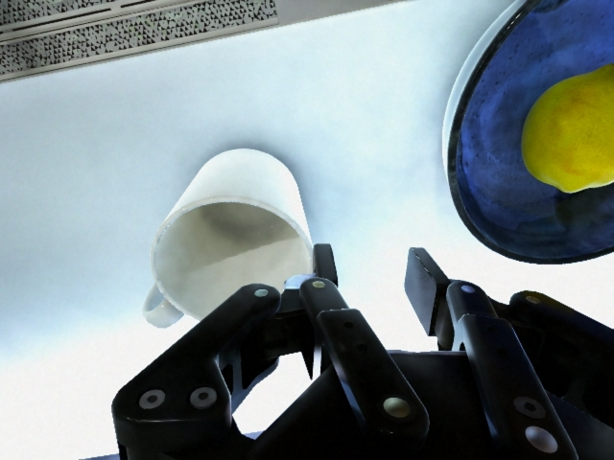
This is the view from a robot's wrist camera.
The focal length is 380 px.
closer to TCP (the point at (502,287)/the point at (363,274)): the point at (363,274)
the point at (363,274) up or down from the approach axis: down
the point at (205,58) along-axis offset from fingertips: 11.8 cm
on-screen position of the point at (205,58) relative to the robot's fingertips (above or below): above
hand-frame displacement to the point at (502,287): right by 16.3 cm, then down by 10.6 cm, then forward by 17.2 cm
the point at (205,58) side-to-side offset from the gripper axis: left by 9.2 cm
